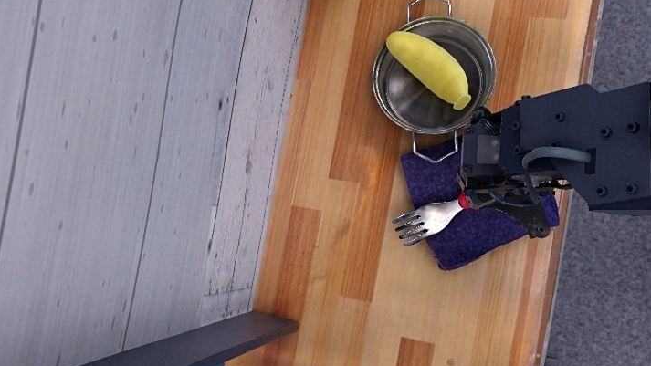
straight-line distance the fork at x=443, y=210 to the banana at x=419, y=63:
12.5 centimetres
the point at x=438, y=68 / the point at x=504, y=141 distance:
18.8 centimetres
camera range to the point at x=354, y=154:
48.0 centimetres
the fork at x=443, y=210 or the point at x=649, y=120 farther away:
The fork at x=443, y=210
depth reading for the banana at x=419, y=63:
44.3 centimetres
